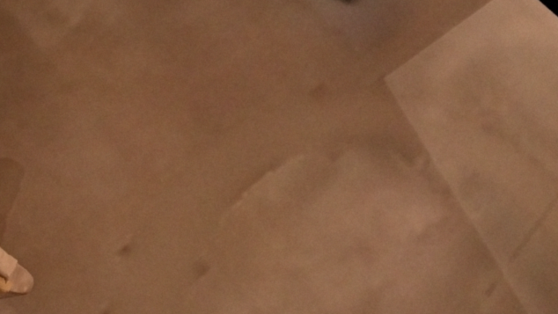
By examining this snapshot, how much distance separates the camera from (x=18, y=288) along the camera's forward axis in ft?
0.837

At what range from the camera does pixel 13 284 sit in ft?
0.830

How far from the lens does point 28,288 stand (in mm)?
262

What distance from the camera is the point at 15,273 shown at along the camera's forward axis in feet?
0.836

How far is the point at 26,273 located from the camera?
0.261 meters

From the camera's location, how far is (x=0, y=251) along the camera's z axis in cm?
24.4

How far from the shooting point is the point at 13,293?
256 millimetres

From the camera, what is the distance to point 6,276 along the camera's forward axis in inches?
9.76

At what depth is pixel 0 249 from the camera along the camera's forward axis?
0.803 ft
